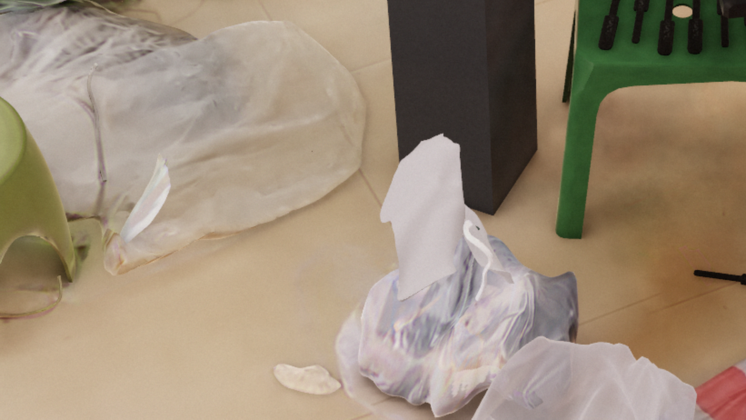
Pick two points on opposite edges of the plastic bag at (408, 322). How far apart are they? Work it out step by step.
Physical size ≈ 24.6 cm
Endpoints: (358, 368), (501, 240)
Size in pixels = √((501 − 358)² + (368 − 240)²) = 192 px
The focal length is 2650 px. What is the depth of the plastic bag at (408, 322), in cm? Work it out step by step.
Distance = focal length × physical size / size in pixels = 2650 × 24.6 / 192 = 339.5 cm
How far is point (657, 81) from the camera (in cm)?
337.1
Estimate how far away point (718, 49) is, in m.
3.372
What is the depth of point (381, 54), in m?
3.803
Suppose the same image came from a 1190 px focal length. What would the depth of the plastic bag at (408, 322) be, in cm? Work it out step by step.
Distance = focal length × physical size / size in pixels = 1190 × 24.6 / 192 = 152.5 cm
